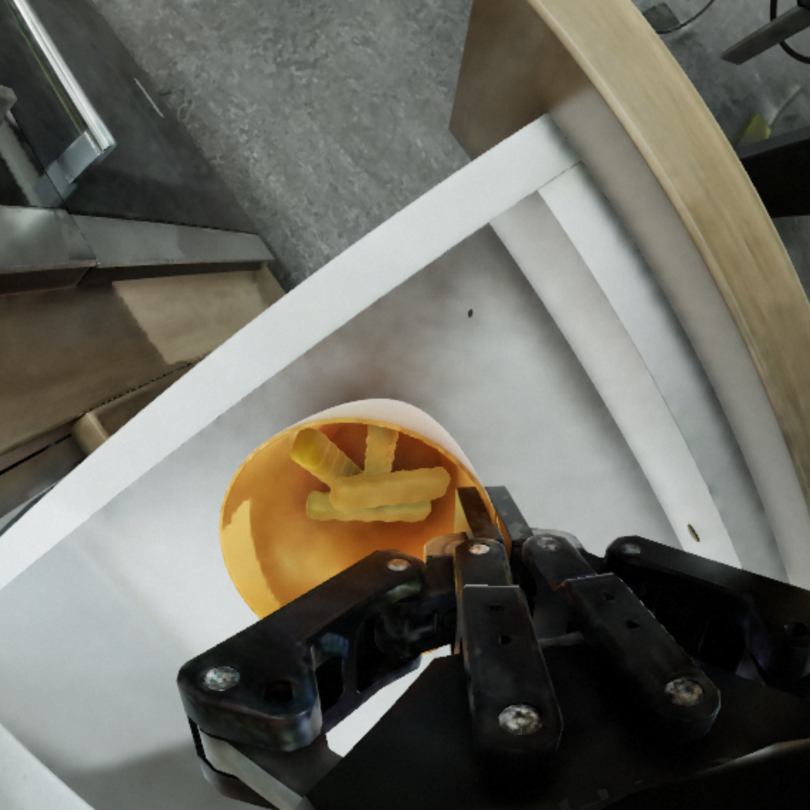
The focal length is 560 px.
Operator: Distance between end-effector fingertips and the toy chip located at (358, 497)? No need to be exact.
Robot: The distance separating the toy chip located at (358, 497) from the fingertips is 4 cm.
